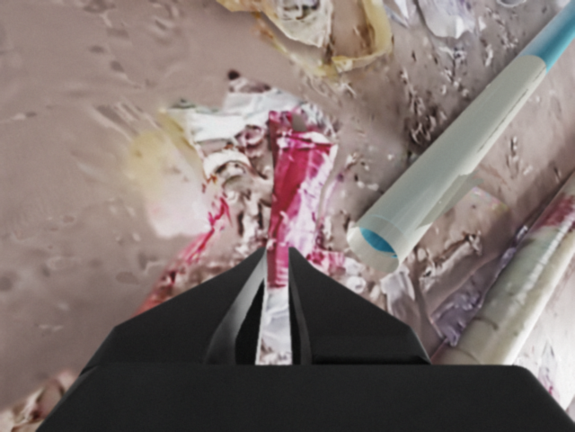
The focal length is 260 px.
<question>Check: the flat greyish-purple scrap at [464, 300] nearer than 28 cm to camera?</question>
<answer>no</answer>
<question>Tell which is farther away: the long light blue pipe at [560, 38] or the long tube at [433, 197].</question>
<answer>the long light blue pipe</answer>
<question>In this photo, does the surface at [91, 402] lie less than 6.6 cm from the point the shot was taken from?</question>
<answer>yes</answer>
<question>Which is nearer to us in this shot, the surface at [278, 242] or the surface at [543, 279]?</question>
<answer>the surface at [278, 242]</answer>
